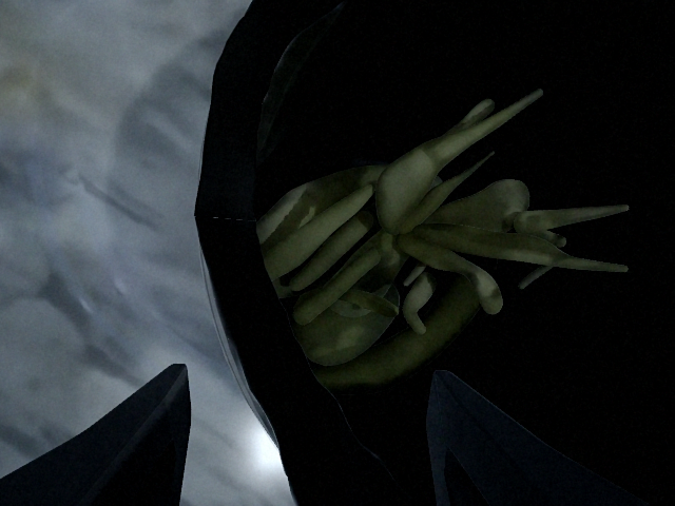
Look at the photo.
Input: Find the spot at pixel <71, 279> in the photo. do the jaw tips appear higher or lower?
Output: Lower.
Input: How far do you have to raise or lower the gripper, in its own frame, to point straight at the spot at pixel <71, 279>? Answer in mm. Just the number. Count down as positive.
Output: 122
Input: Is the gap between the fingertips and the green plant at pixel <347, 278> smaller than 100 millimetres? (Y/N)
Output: N.
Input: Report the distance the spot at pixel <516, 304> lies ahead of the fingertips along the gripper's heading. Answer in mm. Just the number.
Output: 273
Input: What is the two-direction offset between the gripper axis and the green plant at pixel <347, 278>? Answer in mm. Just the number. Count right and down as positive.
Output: (27, 95)
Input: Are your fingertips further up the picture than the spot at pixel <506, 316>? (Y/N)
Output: N.
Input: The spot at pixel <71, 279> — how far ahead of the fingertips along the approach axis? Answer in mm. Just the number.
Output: 245
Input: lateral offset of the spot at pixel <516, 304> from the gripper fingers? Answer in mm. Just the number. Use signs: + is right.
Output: 156
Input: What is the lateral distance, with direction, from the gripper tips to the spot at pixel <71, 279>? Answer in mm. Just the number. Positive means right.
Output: -157
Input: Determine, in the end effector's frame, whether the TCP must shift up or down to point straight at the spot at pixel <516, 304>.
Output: down
